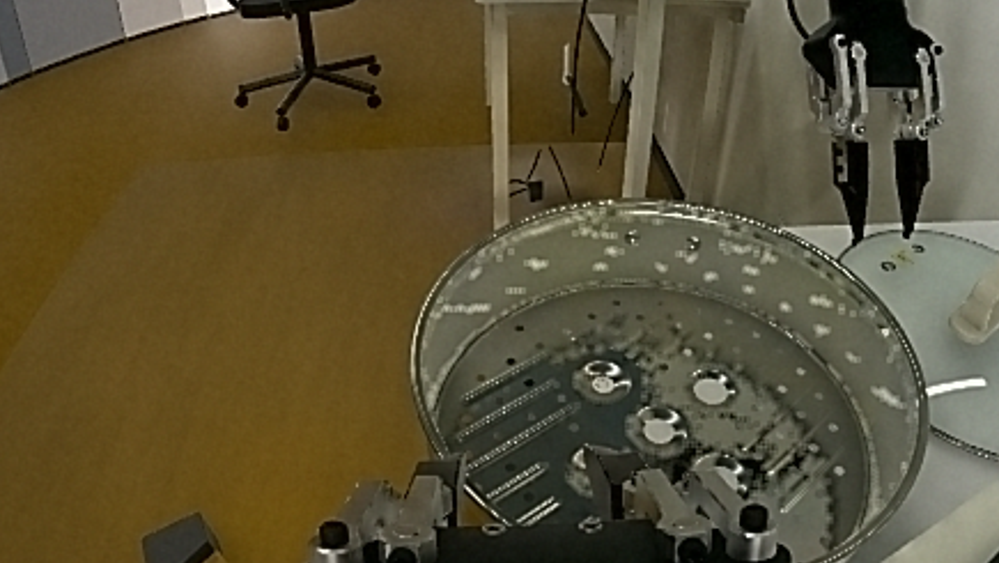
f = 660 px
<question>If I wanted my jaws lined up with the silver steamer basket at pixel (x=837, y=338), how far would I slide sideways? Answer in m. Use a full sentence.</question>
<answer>The left/right gap between the gripper fingers and the silver steamer basket measures 0.225 m right.</answer>
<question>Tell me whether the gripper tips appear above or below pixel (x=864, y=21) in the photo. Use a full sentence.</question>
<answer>In the photo, the gripper tips are below pixel (x=864, y=21).</answer>
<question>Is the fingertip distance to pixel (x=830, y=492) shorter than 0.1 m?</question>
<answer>No.</answer>
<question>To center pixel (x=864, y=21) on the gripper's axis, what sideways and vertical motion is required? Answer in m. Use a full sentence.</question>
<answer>The alignment correction needed for pixel (x=864, y=21) in the tool frame is 0.206 m right and 0.207 m up.</answer>
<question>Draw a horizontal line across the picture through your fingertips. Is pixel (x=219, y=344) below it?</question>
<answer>No.</answer>
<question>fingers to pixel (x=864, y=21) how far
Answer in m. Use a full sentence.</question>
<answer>The Euclidean distance from the gripper fingertips to pixel (x=864, y=21) is 0.311 m.</answer>
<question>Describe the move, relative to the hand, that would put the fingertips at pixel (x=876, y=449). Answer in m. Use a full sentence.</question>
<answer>My fingers reach pixel (x=876, y=449) once I move 0.227 m right, 0.052 m down and 0.134 m forward.</answer>
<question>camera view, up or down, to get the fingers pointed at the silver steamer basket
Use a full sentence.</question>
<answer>In this camera frame, the fingers aim at the silver steamer basket once they move up.</answer>
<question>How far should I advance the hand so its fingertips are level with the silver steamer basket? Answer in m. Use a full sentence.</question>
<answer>The forward offset of the silver steamer basket from the gripper's fingertips along the gripper's axis is 0.194 m.</answer>
